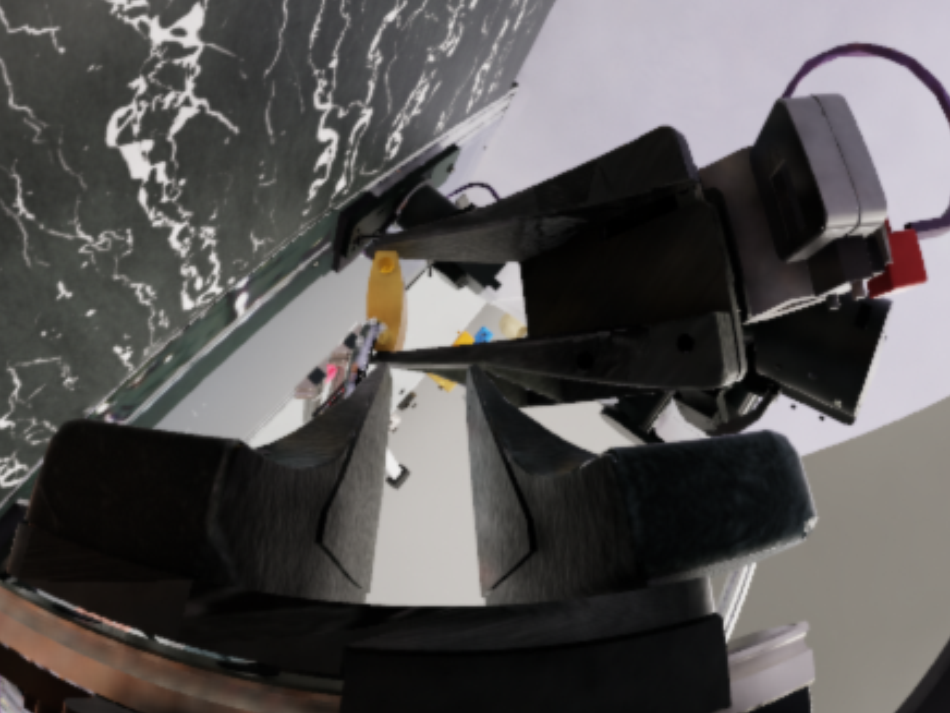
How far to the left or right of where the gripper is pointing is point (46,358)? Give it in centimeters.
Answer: Relative to the jaws, the side-to-side position of point (46,358) is 23.0 centimeters left.
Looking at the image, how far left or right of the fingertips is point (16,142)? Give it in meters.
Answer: Lining my fingers up with point (16,142) takes a sideways move of 0.161 meters left.
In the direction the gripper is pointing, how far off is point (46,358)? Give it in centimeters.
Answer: The gripper's remaining advance to be level with point (46,358) is 2.9 centimeters.
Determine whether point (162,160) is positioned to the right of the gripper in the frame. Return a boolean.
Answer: false
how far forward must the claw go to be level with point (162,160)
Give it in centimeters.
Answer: Looking down the gripper's axis, the fingertips are behind point (162,160) by 10.9 centimeters.
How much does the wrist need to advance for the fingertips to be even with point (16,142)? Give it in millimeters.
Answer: Projected onto the approach axis, the distance from the fingertips to point (16,142) comes to 43 millimeters.
